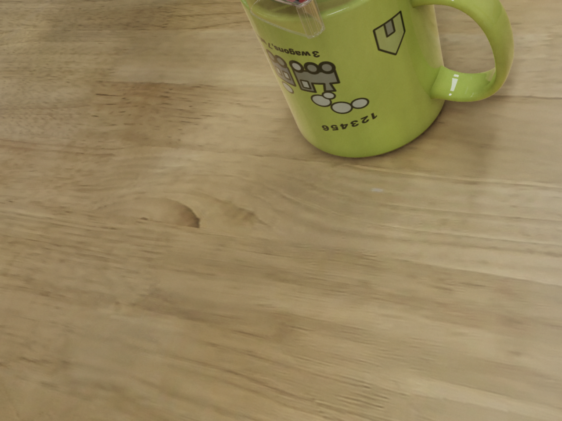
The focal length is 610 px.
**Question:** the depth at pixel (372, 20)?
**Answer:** 9.9 inches.

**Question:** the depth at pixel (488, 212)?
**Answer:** 11.2 inches.

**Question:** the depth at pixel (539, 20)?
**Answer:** 13.2 inches.

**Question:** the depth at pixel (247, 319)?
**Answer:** 11.6 inches.

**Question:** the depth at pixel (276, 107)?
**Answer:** 14.3 inches.

